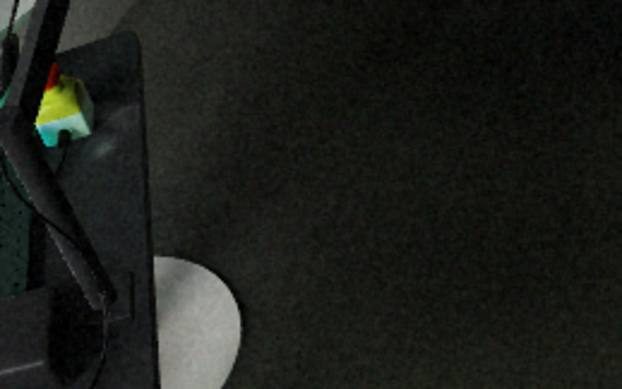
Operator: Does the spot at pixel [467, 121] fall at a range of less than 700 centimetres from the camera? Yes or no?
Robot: Yes
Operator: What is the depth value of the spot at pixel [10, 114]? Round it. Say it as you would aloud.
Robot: One hundred fourteen centimetres
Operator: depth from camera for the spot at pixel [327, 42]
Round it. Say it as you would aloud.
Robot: Three hundred thirty-six centimetres
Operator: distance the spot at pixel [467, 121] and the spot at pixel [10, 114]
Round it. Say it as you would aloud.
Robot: One hundred ninety-three centimetres
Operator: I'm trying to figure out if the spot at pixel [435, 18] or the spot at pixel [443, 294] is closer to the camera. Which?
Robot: The spot at pixel [443, 294]
